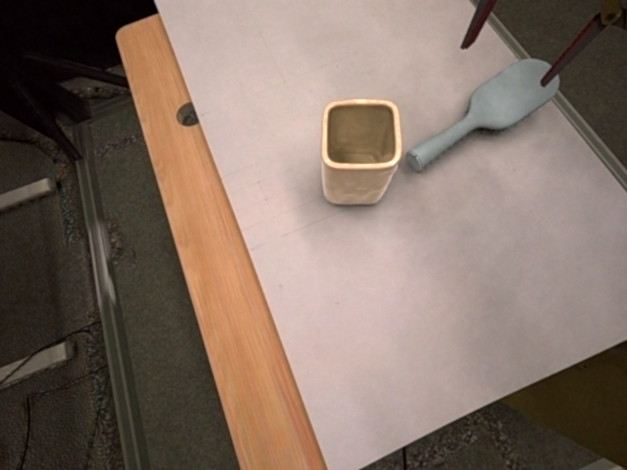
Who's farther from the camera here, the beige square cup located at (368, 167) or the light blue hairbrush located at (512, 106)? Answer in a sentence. The light blue hairbrush, it's more distant.
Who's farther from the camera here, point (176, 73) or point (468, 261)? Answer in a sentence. Point (176, 73), it's more distant.
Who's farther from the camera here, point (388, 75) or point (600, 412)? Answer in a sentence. Point (600, 412), it's more distant.
